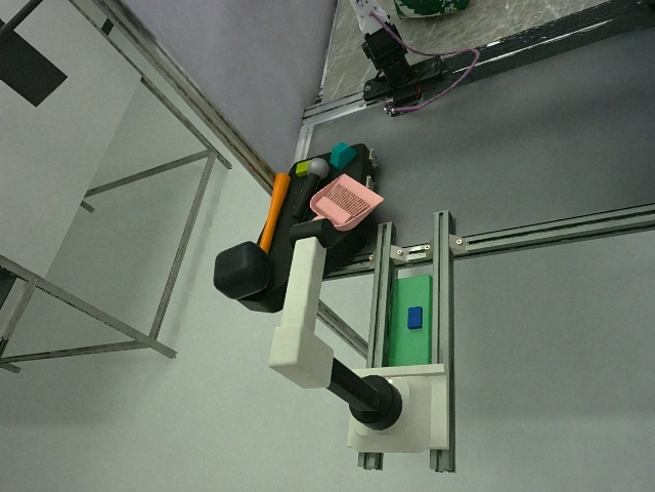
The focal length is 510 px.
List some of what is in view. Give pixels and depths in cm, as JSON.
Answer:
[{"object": "pink dustpan", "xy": [373, 200], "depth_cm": 101.1}, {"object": "orange tapered cylinder", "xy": [279, 188], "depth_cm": 113.7}, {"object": "black rounded block", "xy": [243, 272], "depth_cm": 97.6}, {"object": "teal toy", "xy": [342, 151], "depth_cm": 108.9}, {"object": "microphone", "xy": [311, 182], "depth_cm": 108.8}]

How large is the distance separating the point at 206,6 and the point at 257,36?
0.627ft

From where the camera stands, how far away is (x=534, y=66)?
1084 mm

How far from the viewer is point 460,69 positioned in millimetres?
1199

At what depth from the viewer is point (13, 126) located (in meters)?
1.809

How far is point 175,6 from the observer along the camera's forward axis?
100.9cm

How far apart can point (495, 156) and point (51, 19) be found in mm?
1883

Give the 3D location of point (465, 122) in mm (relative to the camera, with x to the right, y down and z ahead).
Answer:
(294, -264, 1095)

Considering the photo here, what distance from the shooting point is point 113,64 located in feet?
7.389

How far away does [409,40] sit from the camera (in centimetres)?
136.4

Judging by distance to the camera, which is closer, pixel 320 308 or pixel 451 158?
pixel 451 158

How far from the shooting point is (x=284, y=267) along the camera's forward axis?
3.398 ft

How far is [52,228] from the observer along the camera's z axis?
1.871m

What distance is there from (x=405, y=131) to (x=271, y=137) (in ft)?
1.081

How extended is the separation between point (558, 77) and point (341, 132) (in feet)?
1.654

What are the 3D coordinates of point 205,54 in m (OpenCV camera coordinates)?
(-0.256, -0.399, 1.071)

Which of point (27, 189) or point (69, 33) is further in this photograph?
point (69, 33)
